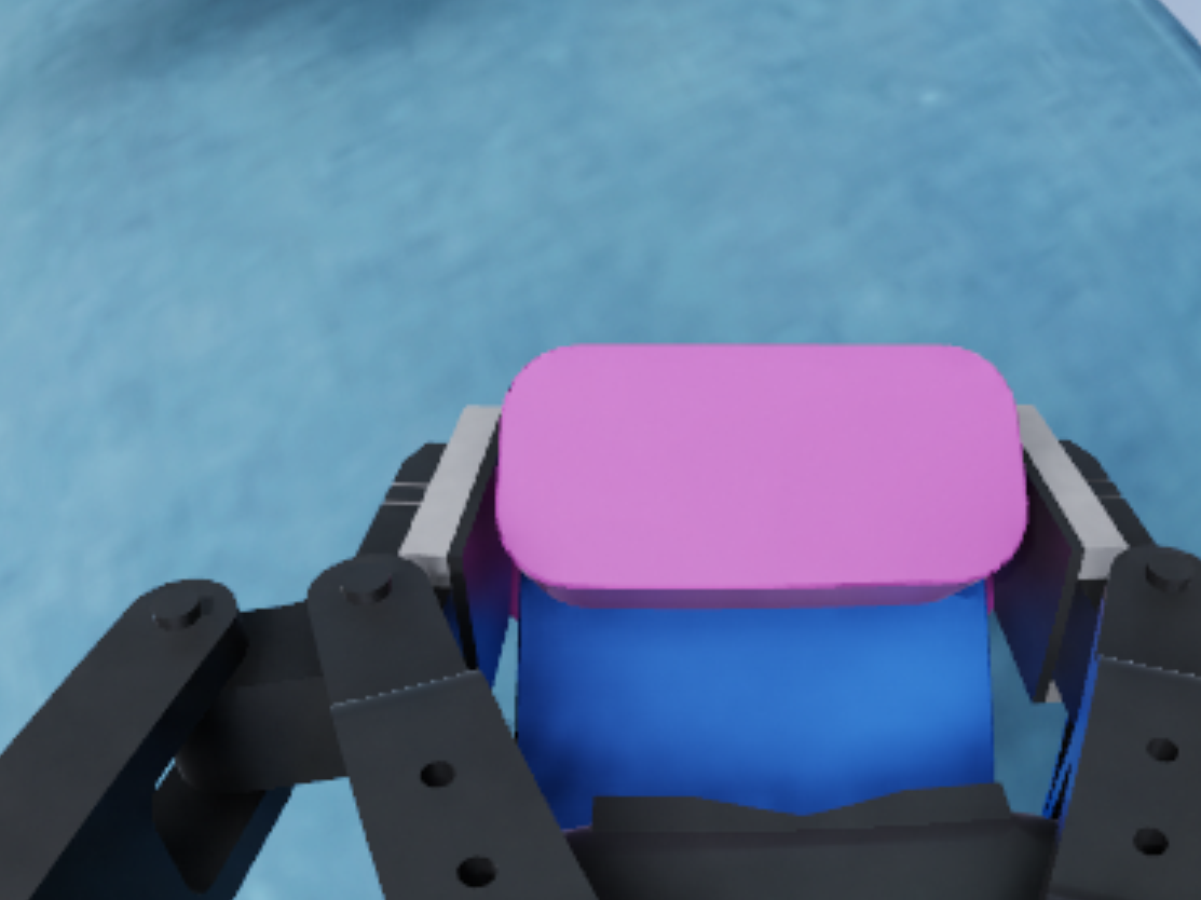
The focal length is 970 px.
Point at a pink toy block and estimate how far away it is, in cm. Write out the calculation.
Pixel: (898, 493)
Edge pixels: (498, 483), (1022, 475)
Apparent span = sqrt((1022 - 498)^2 + (483 - 475)^2) = 524 px
Actual span ≈ 5.8 cm
Distance = focal length * actual span / apparent span = 970 * 5.8 / 524 = 10.7 cm
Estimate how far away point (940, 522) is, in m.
0.103
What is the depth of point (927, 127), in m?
0.246
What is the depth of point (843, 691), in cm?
11.3
